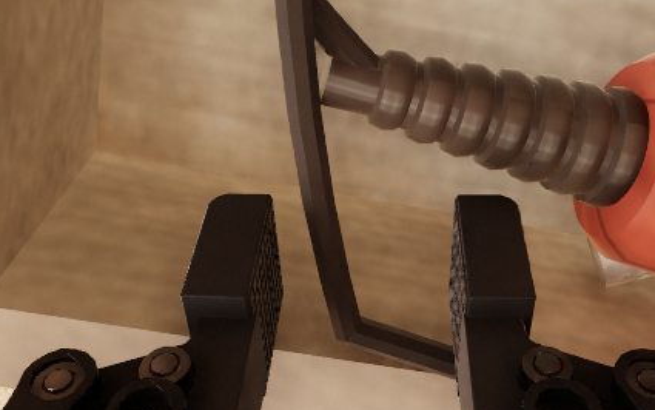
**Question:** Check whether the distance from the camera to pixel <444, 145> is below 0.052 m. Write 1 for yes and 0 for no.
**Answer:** 0

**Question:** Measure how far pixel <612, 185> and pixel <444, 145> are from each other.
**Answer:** Roughly 0.022 m.

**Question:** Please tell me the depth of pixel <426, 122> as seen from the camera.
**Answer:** Roughly 0.093 m.

